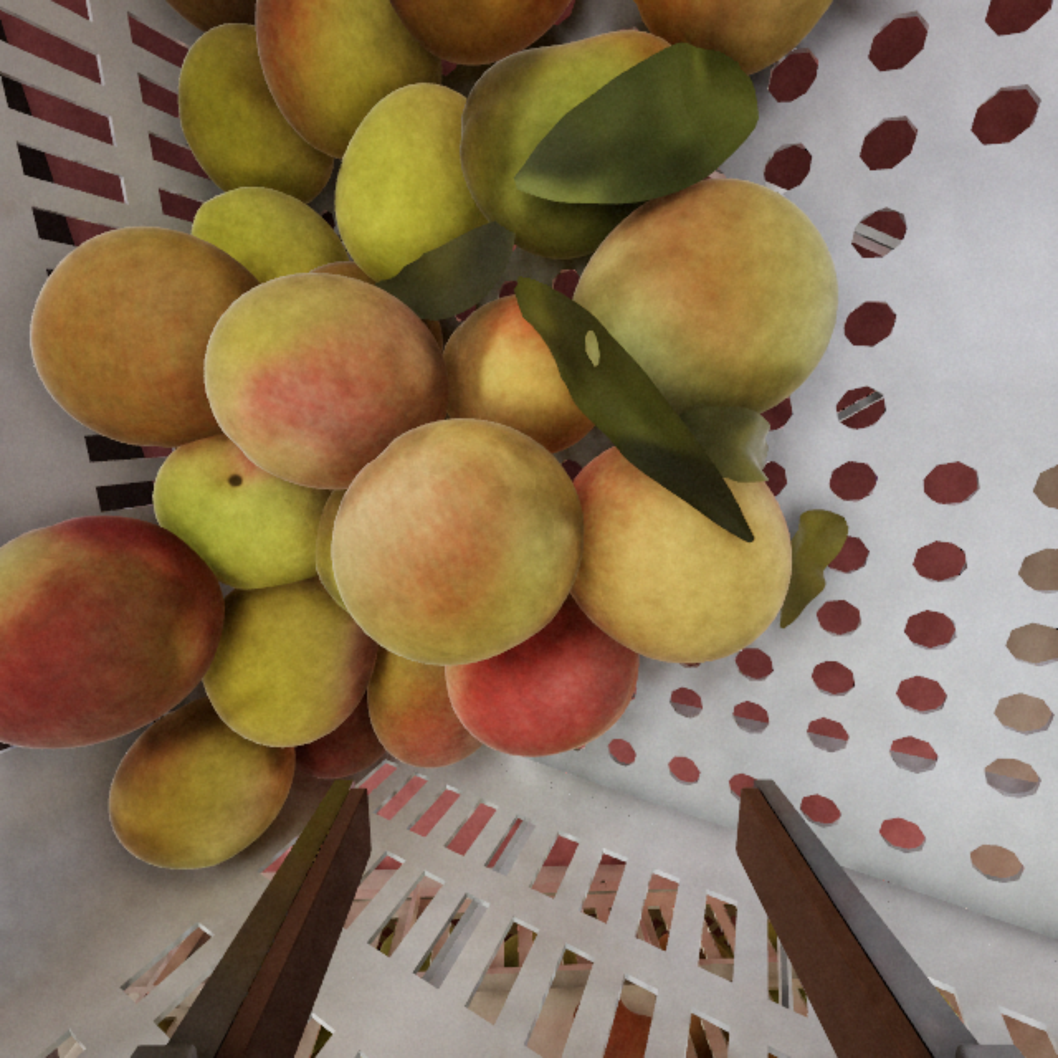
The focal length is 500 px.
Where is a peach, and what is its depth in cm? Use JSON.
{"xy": [415, 582], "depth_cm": 9.5}
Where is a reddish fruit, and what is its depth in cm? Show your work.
Position in the image: (142, 630)
Opposite edges: (112, 515), (112, 738)
Apparent size = 738 − 515 = 223 px
Real size ≈ 5.8 cm
Distance = focal length × real size ÷ apparent size = 500 × 5.8 ÷ 223 = 13.0 cm
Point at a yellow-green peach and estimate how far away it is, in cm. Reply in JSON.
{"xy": [280, 632], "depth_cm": 14.9}
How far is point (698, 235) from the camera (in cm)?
9.6
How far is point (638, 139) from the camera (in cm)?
10.0
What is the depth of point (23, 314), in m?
0.148
